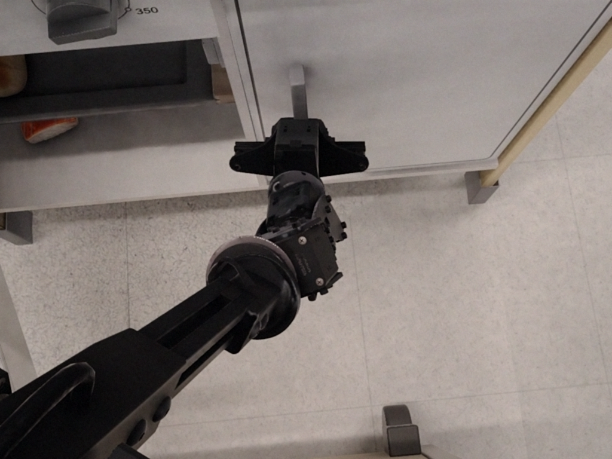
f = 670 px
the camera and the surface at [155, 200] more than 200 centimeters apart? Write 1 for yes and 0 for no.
0

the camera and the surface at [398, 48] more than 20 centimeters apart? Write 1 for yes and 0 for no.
1

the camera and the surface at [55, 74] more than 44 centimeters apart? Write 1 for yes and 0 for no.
1

